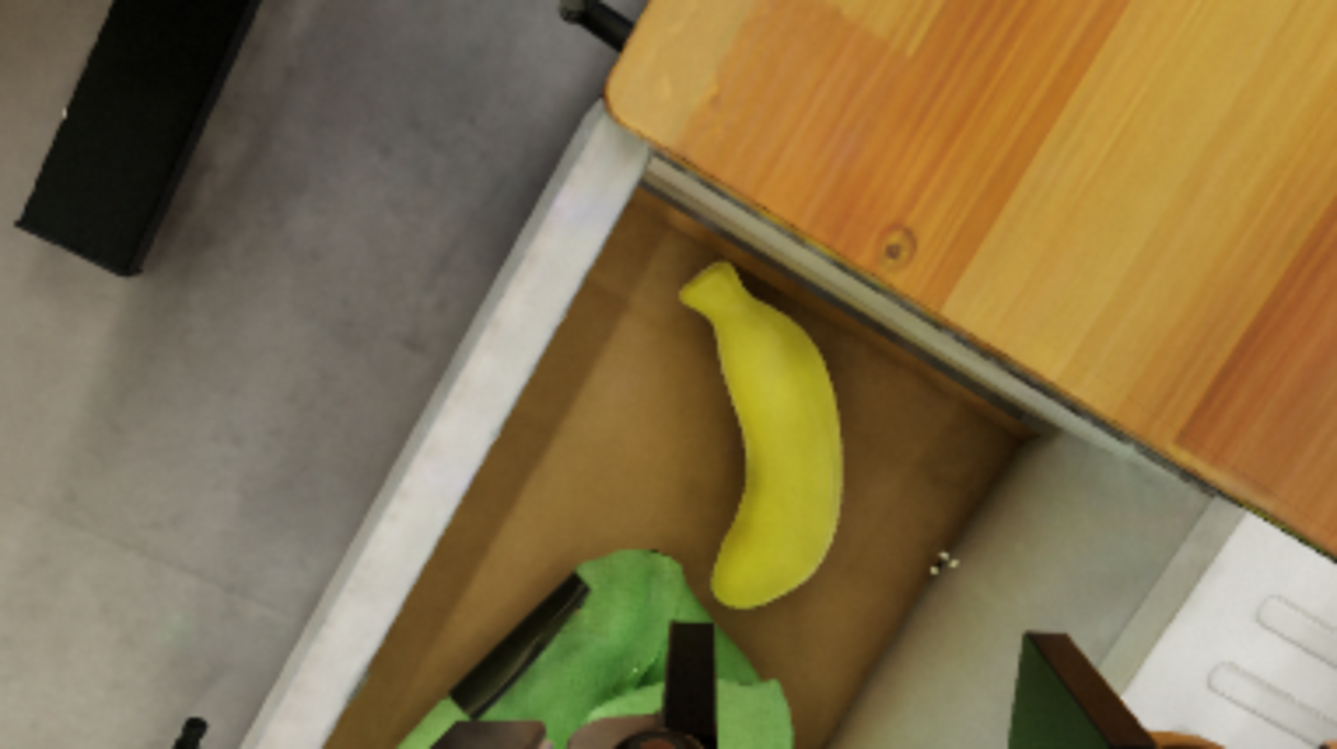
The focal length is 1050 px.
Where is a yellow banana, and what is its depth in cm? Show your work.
Position in the image: (768, 376)
Endpoints: (752, 294), (784, 591)
Size in the image = √((784 - 752)² + (591 - 294)²) = 299 px
Actual size ≈ 8.0 cm
Distance = focal length · actual size / size in the image = 1050 · 8.0 / 299 = 28.1 cm
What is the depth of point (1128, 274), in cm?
20.9
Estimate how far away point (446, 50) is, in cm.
70.3
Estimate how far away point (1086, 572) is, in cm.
26.8
